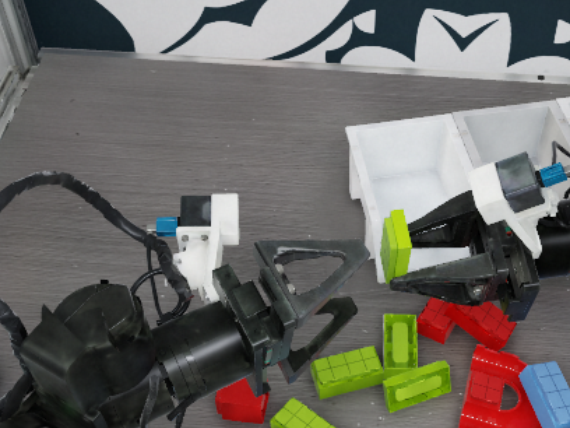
What's the camera depth reading for the green toy brick at pixel (404,350)? No need to be exact.
Answer:
0.86 m
Let me know the depth of the surface at (284,386). No need to be exact.
Answer:
0.87 m
In terms of distance to the camera, which is greater: the surface at (243,88) or the surface at (390,354)?
Answer:
The surface at (243,88)
I'd like the distance from the camera to the surface at (143,175). No need to be exact.
Answer:
1.07 m
